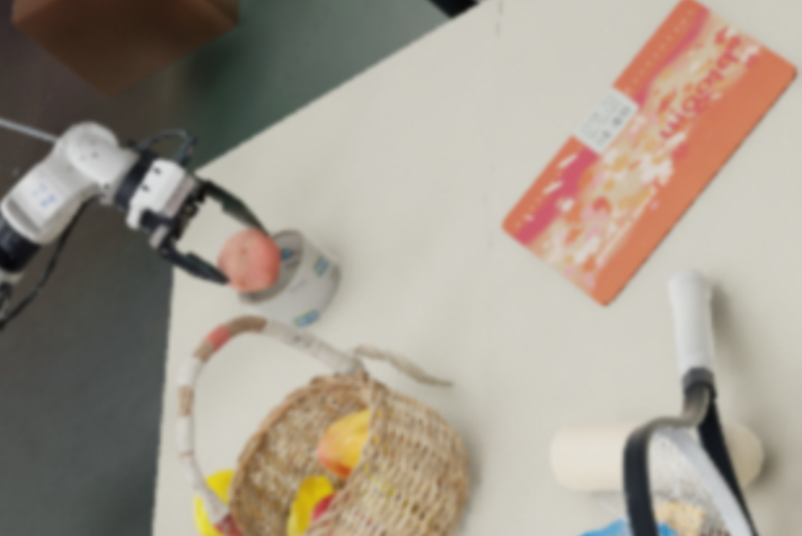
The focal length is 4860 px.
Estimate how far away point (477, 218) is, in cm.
442.5
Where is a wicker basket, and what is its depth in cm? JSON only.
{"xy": [415, 469], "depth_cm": 427.2}
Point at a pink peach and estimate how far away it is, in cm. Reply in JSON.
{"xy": [249, 252], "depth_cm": 448.3}
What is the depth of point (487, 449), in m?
4.24
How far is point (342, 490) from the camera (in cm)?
415.4
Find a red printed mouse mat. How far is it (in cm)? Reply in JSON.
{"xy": [658, 125], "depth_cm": 430.1}
